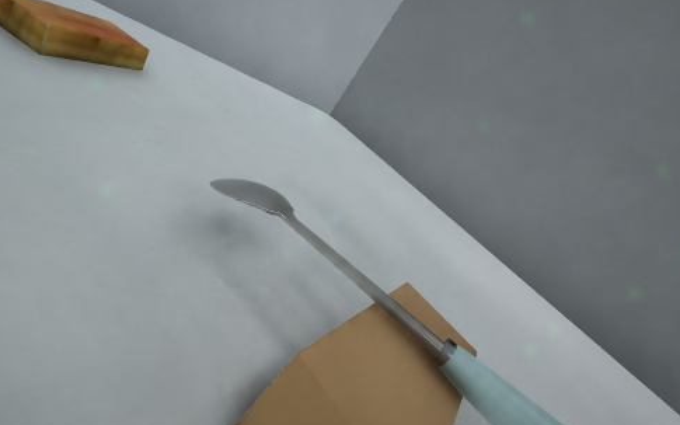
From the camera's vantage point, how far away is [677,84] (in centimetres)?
31.0

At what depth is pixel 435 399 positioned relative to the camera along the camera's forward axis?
0.219ft

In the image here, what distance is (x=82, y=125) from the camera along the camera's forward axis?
11.4cm

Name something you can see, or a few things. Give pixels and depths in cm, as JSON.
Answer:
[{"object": "spoon", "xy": [487, 396], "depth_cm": 6.9}, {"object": "orange-brown block", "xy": [94, 41], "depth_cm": 15.1}]

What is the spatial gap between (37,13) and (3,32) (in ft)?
0.054

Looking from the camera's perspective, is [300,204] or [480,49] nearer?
[300,204]

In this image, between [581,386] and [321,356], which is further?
[581,386]

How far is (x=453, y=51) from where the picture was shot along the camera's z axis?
0.424m

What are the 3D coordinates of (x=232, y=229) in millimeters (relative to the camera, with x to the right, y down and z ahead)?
(-41, 6, 118)

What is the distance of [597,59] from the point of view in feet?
1.123

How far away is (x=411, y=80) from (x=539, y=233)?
26.3cm

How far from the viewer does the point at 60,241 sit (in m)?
0.074

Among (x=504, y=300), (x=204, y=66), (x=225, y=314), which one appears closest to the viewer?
(x=225, y=314)

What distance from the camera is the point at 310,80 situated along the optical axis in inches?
17.92

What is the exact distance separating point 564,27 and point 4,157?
48.0 cm

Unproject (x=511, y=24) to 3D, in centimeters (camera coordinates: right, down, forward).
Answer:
(20.8, -22.9, 38.7)

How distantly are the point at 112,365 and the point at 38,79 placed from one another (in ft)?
0.409

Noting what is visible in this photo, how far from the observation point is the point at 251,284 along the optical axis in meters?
0.102
